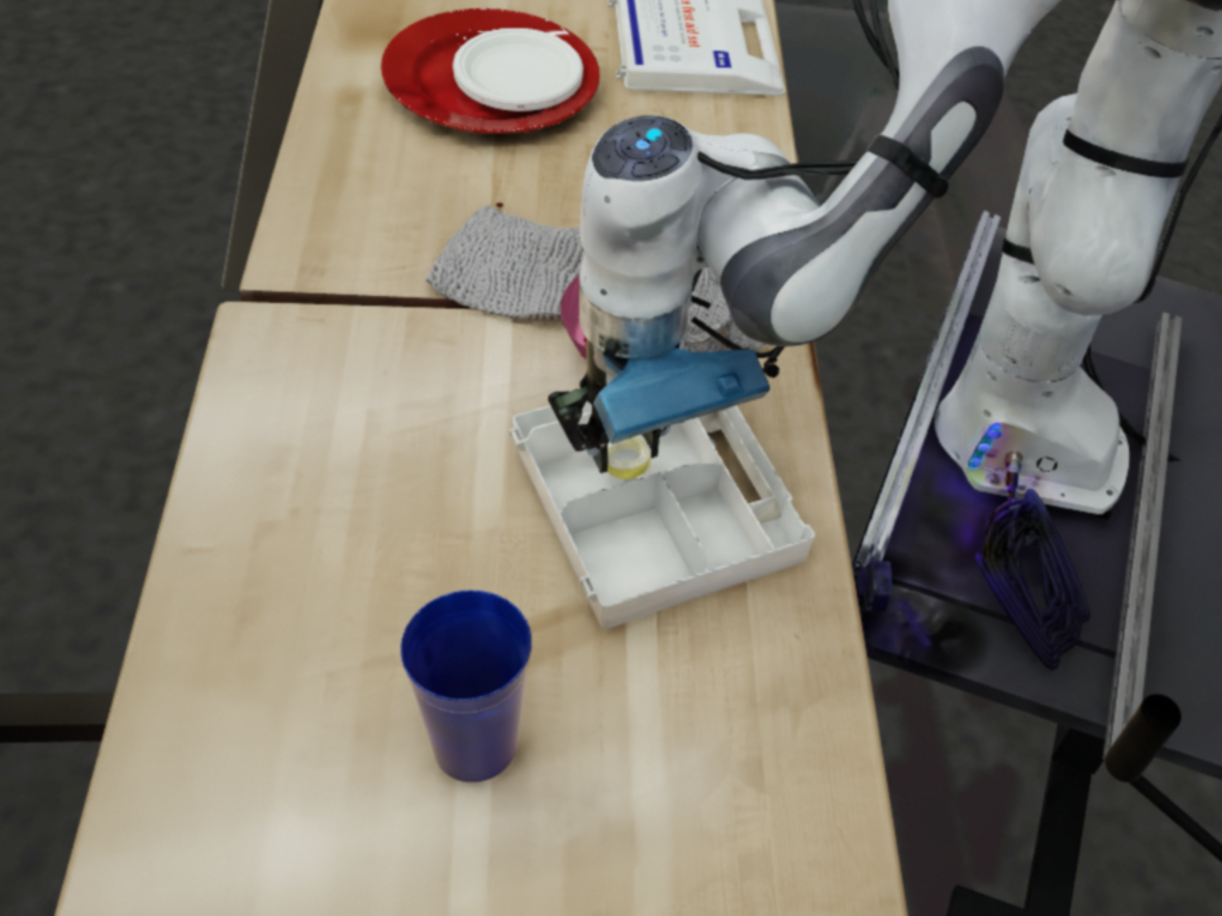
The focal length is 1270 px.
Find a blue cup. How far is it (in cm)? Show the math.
Position in the image: (467, 706)
Edge pixels: (413, 686), (523, 686)
Size in pixels = 523 - 413 = 110 px
Real size ~ 7.8 cm
Distance from the camera = focal length * real size / size in pixels = 1270 * 7.8 / 110 = 90.1 cm
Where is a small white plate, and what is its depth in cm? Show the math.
Position in the image: (533, 58)
Edge pixels: (453, 69), (583, 69)
Size in pixels = 583 - 453 = 130 px
Real size ~ 15.4 cm
Distance from the camera = focal length * real size / size in pixels = 1270 * 15.4 / 130 = 150.4 cm
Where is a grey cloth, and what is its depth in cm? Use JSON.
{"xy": [517, 281], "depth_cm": 131.8}
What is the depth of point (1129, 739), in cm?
82.5
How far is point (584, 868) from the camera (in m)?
0.944
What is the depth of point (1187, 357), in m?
1.634
